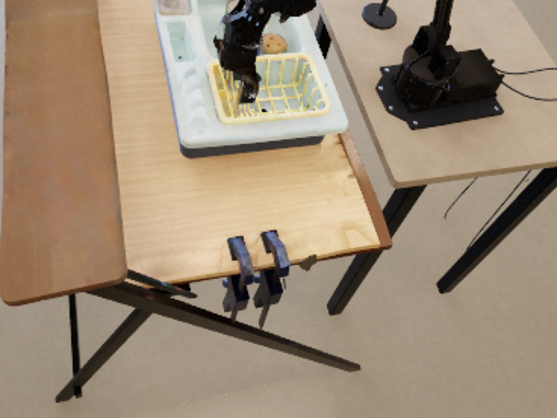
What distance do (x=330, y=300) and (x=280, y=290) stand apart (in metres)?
0.74

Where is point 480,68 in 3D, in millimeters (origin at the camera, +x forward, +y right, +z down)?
(1071, 382, -265)

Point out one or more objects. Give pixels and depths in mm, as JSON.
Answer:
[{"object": "yellow dish rack", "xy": [224, 96], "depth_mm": 896}, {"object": "blue clamp", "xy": [241, 294], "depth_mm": 872}]

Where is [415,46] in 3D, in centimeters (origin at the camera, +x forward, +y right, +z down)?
(101.8, 24.7, -29.3)

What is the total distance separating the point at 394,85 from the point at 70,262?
0.67 metres

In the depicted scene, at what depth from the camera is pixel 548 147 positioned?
1.08m

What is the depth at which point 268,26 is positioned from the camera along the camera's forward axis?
106.8cm

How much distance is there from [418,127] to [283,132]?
1.011 ft

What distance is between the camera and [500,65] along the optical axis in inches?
46.41

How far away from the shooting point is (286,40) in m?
1.05

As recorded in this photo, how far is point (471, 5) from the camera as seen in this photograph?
1270 mm

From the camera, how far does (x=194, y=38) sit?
3.088ft

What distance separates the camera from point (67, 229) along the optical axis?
2.371ft

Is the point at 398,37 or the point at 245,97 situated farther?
the point at 398,37

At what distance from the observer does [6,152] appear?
765 millimetres

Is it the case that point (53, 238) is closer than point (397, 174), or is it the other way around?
point (53, 238)

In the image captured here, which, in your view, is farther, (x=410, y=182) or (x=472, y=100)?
(x=472, y=100)

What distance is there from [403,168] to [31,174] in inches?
23.36
